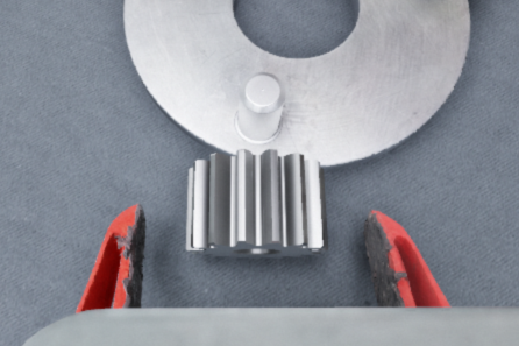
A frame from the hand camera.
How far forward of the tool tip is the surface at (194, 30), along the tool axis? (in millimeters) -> About 78 mm along the axis.
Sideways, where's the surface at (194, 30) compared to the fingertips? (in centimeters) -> Estimate: 2.2 cm to the left.
